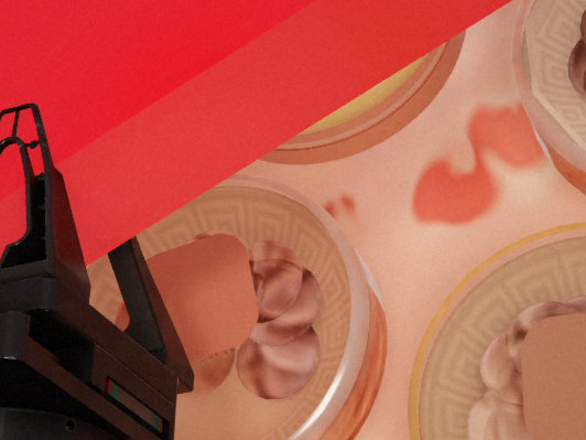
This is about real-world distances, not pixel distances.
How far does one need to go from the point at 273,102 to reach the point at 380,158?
9.9 cm

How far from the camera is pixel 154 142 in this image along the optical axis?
15.78 inches

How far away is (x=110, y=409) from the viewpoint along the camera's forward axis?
36.4 cm

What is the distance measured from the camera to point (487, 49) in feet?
1.65

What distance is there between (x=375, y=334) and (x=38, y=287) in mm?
141

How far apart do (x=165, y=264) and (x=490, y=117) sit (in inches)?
4.92

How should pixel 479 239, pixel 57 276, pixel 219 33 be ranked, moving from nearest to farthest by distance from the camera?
pixel 57 276 < pixel 219 33 < pixel 479 239

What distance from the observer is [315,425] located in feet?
1.41

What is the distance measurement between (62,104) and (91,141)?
0.02m

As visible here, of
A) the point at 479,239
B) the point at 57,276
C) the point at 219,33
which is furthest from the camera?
the point at 479,239

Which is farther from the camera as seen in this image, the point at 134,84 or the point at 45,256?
the point at 134,84

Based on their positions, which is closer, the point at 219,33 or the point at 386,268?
the point at 219,33

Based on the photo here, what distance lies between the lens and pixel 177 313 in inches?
18.13

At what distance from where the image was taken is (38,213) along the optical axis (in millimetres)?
380

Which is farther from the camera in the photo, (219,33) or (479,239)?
(479,239)

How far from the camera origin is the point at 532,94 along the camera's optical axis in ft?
1.49

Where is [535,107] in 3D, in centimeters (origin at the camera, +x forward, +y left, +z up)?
(45.2, -7.9, 3.6)

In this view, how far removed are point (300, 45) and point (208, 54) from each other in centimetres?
2.6

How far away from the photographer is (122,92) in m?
0.40

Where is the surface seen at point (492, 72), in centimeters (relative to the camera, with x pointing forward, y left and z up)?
(49.7, -7.1, 5.3)

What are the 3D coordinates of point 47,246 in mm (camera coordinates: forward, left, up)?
(358, 63, -7)

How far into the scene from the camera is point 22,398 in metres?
0.35

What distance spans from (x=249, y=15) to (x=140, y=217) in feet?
0.23
